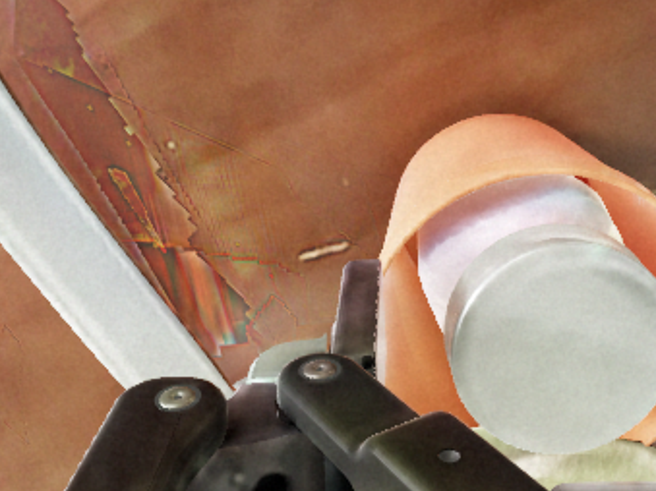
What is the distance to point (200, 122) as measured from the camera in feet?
0.828

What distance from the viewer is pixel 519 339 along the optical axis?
0.148 meters

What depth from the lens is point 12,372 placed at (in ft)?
0.946

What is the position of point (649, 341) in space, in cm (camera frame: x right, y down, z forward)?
(5.8, 1.7, 14.7)

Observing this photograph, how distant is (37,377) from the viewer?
288mm

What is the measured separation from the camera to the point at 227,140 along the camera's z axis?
0.833 feet

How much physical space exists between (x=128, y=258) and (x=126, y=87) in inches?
3.41

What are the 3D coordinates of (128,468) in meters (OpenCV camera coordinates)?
(-0.022, 0.025, 0.099)

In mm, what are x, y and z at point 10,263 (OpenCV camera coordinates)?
(-97, 6, 274)

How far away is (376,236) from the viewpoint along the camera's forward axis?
0.262 meters

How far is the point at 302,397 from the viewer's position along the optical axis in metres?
0.110

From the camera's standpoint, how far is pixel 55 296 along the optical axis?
18.6 cm

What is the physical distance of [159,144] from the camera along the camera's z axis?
0.839 feet
